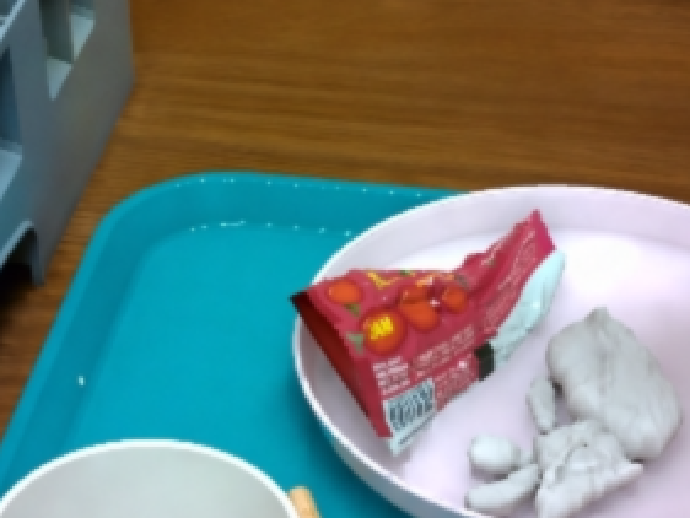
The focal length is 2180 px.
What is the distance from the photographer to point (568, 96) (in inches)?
34.54

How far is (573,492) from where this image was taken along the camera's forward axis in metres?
0.64

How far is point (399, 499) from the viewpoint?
2.110 feet

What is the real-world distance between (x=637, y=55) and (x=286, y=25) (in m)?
0.15

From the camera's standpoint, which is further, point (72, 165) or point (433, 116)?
point (433, 116)

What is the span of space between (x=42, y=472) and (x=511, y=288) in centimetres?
23.3

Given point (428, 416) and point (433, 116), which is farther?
point (433, 116)

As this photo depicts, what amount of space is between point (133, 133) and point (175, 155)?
0.076 ft

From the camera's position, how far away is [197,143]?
33.13 inches

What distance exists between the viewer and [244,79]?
2.897ft

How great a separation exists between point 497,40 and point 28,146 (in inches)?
9.98

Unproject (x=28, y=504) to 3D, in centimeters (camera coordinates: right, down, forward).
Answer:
(-7.8, 6.0, 53.5)

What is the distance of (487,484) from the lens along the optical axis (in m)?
0.65

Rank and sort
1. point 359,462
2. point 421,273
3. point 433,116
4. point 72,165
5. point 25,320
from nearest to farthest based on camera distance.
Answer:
point 359,462
point 421,273
point 25,320
point 72,165
point 433,116

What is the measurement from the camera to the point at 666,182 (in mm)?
826

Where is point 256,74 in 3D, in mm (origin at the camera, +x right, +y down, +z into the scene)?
(-36, -75, 886)

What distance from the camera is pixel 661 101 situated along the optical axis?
876 mm
